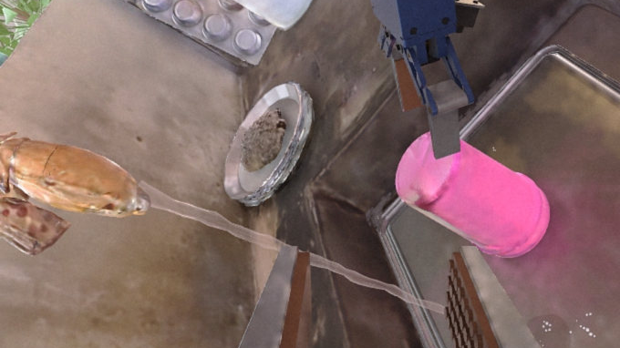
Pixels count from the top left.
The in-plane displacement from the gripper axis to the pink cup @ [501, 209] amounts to 5.3 inches right and 5.0 inches down.
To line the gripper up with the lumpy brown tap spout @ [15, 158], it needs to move 6.3 inches left.
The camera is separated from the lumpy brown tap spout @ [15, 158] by 8.7 inches.
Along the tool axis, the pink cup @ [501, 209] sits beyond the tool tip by 11.9 inches.
